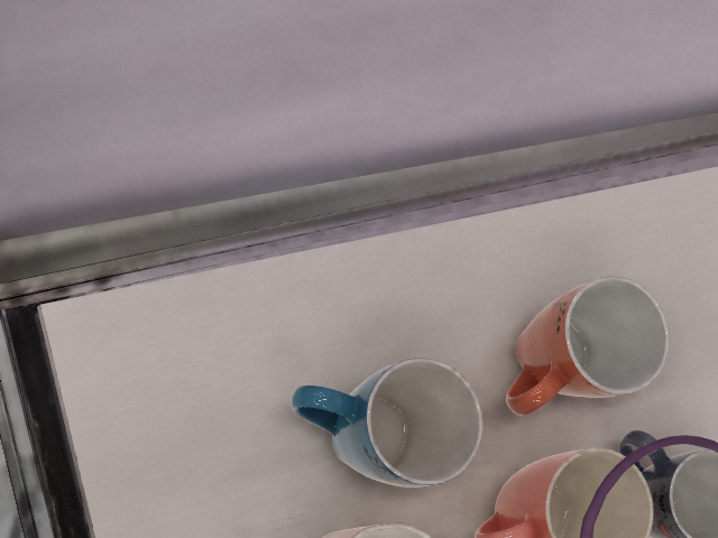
<question>Report the depth value at the point at x=706, y=145.</question>
<answer>approximately 131.5 centimeters</answer>
<question>Not the pixel distance, the real one: how far is the point at x=67, y=487 from the orange mug at x=569, y=352?</question>
<answer>approximately 34.7 centimeters</answer>
<question>Depth of the point at x=456, y=147 from the viewer?</question>
<answer>approximately 121.6 centimeters</answer>
<question>What's the depth of the blue mug at x=399, y=445 in this frame?</question>
<answer>approximately 114.4 centimeters</answer>
<question>please estimate depth for the point at x=678, y=226</question>
<answer>approximately 127.4 centimeters</answer>
<question>How far from the camera would you say the orange mug at x=569, y=352 is?</question>
<answer>approximately 110.2 centimeters</answer>
